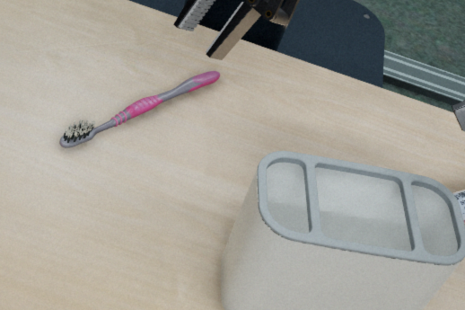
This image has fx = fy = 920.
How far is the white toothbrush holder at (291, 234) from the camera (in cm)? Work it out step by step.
True span ≈ 15.7 cm
Edge pixels: (231, 231), (455, 269)
Apparent span = √((455 − 231)² + (269 − 231)²) = 227 px
Distance = focal length × true span ÷ apparent span = 920 × 15.7 ÷ 227 = 63.6 cm
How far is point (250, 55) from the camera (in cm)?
90.7
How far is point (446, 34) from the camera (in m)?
2.11
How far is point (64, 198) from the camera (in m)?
0.71
